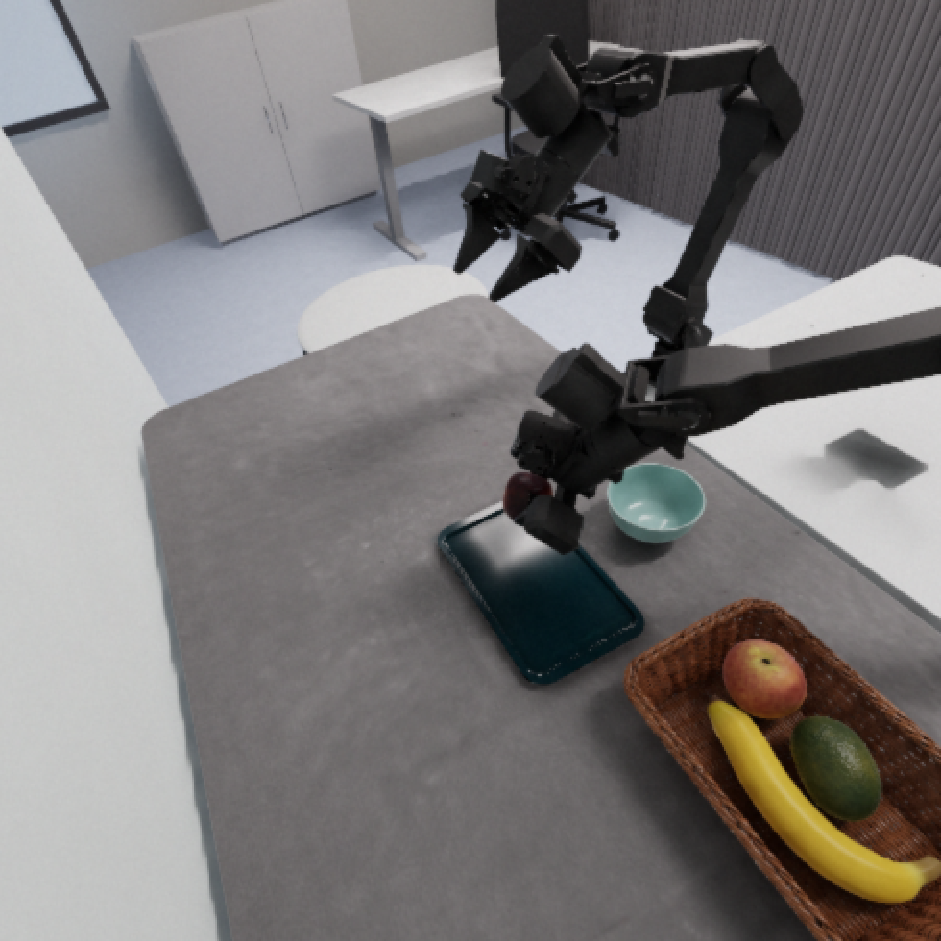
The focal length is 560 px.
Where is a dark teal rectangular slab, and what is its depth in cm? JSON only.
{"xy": [548, 628], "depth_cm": 68.0}
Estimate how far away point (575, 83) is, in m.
0.572
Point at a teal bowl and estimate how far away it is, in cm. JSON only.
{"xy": [648, 511], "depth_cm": 77.9}
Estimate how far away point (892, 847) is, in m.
0.488
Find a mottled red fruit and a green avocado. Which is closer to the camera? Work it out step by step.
Mottled red fruit: at (778, 694), depth: about 52.2 cm
Green avocado: at (857, 786), depth: about 47.2 cm
Compare the depths: 47.2 < 52.2
Closer to the camera: green avocado
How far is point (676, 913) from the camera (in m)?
0.487
